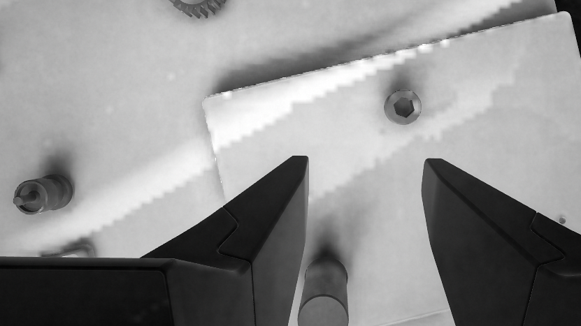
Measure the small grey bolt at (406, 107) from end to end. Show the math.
True size ≈ 1.4 cm
Edge pixels: (383, 107), (421, 107)
Size in pixels = 421 - 383 = 38 px
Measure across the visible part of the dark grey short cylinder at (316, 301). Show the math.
True size ≈ 1.5 cm
Edge pixels: (300, 301), (347, 301)
Size in pixels = 347 - 300 = 47 px
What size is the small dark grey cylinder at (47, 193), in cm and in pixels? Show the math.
True size ≈ 2.2 cm
Edge pixels: (13, 202), (71, 187)
Size in pixels = √((71 - 13)² + (202 - 187)²) = 60 px
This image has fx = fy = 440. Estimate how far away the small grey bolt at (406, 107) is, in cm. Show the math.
Distance from the camera = focal length · true size / size in pixels = 440 · 1.4 / 38 = 16.2 cm
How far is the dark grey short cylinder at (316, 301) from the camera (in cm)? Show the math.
Distance from the camera = focal length · true size / size in pixels = 440 · 1.5 / 47 = 14.0 cm
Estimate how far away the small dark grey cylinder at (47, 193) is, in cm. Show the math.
Distance from the camera = focal length · true size / size in pixels = 440 · 2.2 / 60 = 16.1 cm
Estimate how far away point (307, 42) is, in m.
0.185
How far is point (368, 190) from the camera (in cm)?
17.2
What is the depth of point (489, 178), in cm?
17.3
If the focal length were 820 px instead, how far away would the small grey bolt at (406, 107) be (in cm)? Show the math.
Distance from the camera = focal length · true size / size in pixels = 820 · 1.4 / 38 = 30.2 cm
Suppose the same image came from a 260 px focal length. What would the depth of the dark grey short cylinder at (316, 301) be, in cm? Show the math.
Distance from the camera = focal length · true size / size in pixels = 260 · 1.5 / 47 = 8.3 cm
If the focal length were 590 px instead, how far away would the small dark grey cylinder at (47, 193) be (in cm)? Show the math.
Distance from the camera = focal length · true size / size in pixels = 590 · 2.2 / 60 = 21.6 cm
